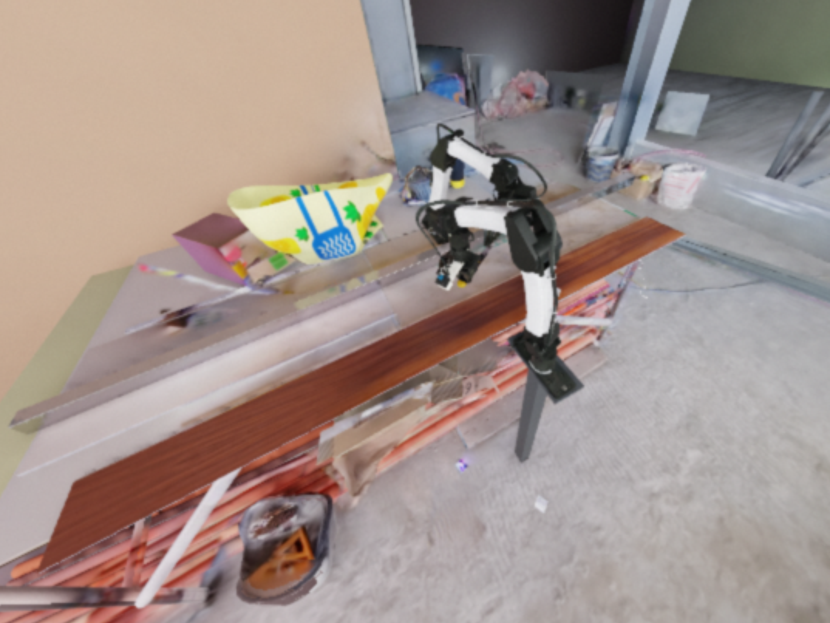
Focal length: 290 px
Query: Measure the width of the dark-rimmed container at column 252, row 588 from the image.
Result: 33.5cm
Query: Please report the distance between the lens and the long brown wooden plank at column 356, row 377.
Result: 83.1cm
